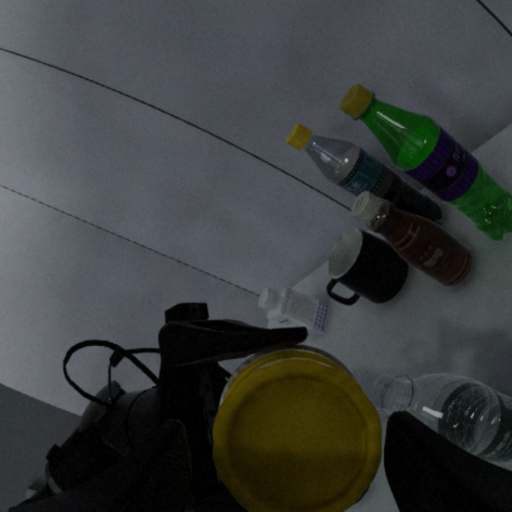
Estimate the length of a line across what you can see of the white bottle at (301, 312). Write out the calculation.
Physical size ≈ 13.2 cm
Edge pixels: (260, 296), (326, 323)
Size in the image = √((326 - 260)² + (323 - 296)²) = 71 px
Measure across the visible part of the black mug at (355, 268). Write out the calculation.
Physical size ≈ 12.1 cm
Edge pixels: (329, 255), (400, 290)
Size in the image = √((400 - 329)² + (290 - 255)²) = 79 px
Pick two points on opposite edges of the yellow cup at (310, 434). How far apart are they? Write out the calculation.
Physical size ≈ 4.8 cm
Edge pixels: (212, 434), (381, 434)
Size in the image = 381 - 212 = 169 px
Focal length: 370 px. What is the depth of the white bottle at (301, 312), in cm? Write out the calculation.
Distance = focal length · physical size / size in the image = 370 · 13.2 / 71 = 68.8 cm
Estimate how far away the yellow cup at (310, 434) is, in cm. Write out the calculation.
Distance = focal length · physical size / size in the image = 370 · 4.8 / 169 = 10.5 cm
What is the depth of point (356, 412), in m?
0.104
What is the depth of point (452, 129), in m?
0.460
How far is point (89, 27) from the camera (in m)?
0.371
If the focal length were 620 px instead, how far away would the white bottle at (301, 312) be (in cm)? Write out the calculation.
Distance = focal length · physical size / size in the image = 620 · 13.2 / 71 = 115.3 cm
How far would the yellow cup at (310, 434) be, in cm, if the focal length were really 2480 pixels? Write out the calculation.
Distance = focal length · physical size / size in the image = 2480 · 4.8 / 169 = 70.4 cm
